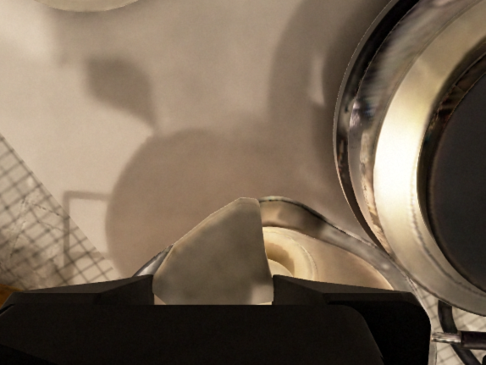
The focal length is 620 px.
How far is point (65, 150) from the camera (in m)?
0.267
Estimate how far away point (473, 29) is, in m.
0.183
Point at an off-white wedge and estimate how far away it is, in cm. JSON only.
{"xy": [211, 268], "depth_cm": 18.6}
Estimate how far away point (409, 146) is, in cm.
19.6
